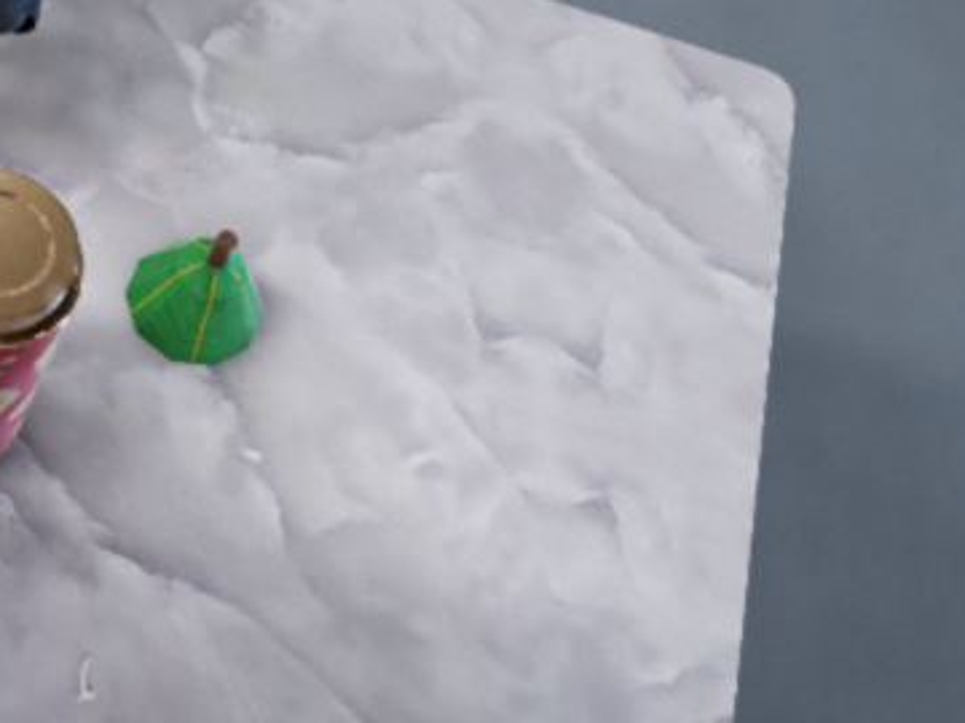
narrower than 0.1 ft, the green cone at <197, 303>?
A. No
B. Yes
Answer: A.
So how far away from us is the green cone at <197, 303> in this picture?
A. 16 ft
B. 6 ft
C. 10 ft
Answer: B.
